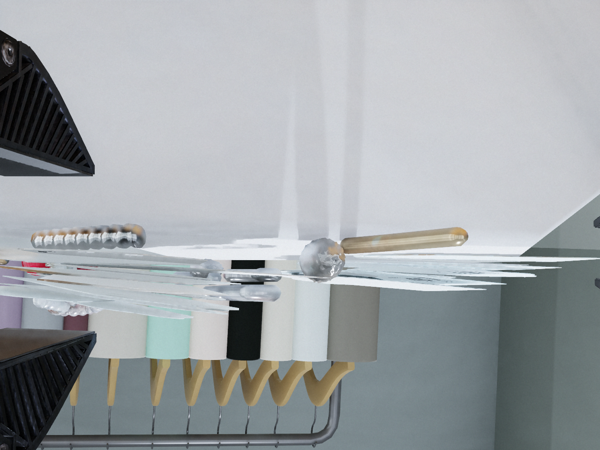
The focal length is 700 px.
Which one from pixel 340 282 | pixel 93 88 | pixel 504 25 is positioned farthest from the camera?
pixel 340 282

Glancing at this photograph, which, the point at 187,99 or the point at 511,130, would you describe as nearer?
the point at 187,99

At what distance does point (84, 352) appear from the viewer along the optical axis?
18.6 cm

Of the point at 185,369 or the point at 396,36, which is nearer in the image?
the point at 396,36

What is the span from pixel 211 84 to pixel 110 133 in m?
0.040

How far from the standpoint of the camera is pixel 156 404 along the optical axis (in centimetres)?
132.1

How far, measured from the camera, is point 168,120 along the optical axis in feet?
0.816

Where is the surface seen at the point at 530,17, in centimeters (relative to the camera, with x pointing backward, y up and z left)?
(-29.1, 8.7, -9.6)

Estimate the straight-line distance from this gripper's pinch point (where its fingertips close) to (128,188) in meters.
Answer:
0.054

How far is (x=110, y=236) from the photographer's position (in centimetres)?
18.7

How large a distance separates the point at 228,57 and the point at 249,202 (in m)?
0.053

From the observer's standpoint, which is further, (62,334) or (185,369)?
(185,369)

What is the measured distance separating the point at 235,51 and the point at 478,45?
101 mm

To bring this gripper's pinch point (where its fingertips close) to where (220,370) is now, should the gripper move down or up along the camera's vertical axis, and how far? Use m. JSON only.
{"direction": "down", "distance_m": 0.289}

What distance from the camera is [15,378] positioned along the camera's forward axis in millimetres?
152

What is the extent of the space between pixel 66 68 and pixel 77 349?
0.346 feet

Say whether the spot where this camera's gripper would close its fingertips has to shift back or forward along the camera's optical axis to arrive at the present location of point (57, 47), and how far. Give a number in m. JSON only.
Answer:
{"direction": "forward", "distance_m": 0.040}

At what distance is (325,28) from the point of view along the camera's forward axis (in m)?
0.264

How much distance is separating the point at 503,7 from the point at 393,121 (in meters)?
0.069

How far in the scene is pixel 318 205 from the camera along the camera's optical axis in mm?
266

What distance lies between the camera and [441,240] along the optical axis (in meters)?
0.229

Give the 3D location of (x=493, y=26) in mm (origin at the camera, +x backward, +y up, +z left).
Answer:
(-286, 81, -79)

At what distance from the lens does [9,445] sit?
0.489 ft

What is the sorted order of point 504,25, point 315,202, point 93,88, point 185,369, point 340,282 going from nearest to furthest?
point 93,88 < point 315,202 < point 504,25 < point 340,282 < point 185,369

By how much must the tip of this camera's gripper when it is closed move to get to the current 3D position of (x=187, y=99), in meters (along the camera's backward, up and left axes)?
(-0.053, 0.053, -0.029)

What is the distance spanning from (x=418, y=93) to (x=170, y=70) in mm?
97

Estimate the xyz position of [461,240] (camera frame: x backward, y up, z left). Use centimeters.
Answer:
(-22.4, -0.5, -5.2)
